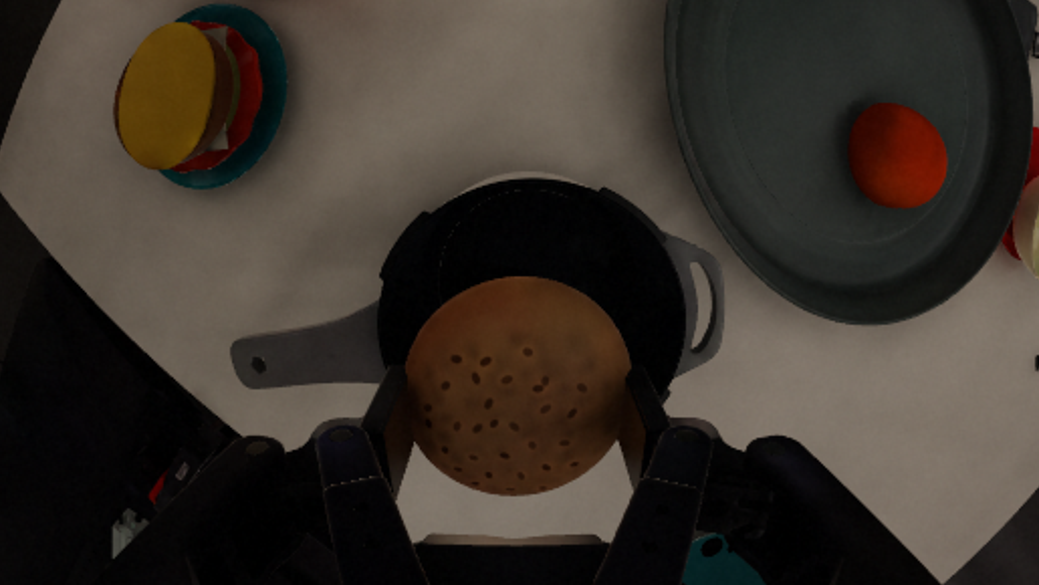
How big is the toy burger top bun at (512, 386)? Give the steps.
Physical size ~ 5.8 cm
Edges: (407, 386), (624, 386)
Size in pixels = 624 - 407 = 217 px
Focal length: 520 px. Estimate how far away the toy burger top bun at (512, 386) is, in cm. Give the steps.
Distance from the camera = focal length * physical size / size in pixels = 520 * 5.8 / 217 = 13.9 cm
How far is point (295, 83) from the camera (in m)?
0.223
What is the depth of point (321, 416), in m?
0.290
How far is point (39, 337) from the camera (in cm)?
27.9
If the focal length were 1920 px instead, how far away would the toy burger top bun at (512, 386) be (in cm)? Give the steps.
Distance from the camera = focal length * physical size / size in pixels = 1920 * 5.8 / 217 = 51.3 cm
